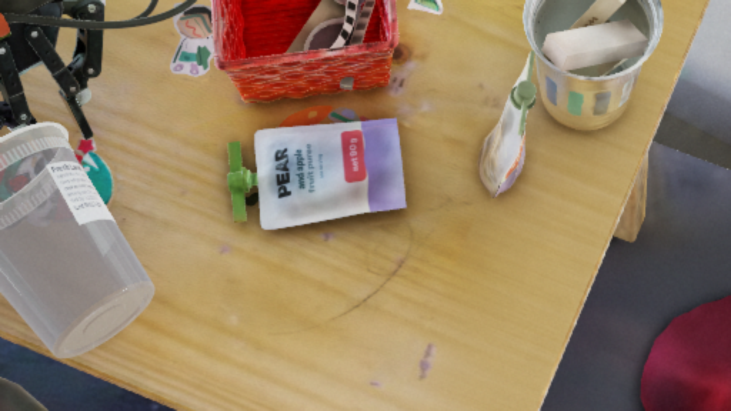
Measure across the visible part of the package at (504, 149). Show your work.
True size: about 3.5 cm
Edge pixels: (485, 138), (523, 160)
Apparent size = sqrt((523 - 485)^2 + (160 - 138)^2) = 44 px
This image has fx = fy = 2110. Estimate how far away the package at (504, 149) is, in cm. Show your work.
Distance from the camera = focal length * true size / apparent size = 2110 * 3.5 / 44 = 167.8 cm
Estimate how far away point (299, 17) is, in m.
1.632
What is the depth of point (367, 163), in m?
1.558
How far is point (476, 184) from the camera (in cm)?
157.4
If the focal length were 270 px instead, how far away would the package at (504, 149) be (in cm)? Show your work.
Distance from the camera = focal length * true size / apparent size = 270 * 3.5 / 44 = 21.5 cm
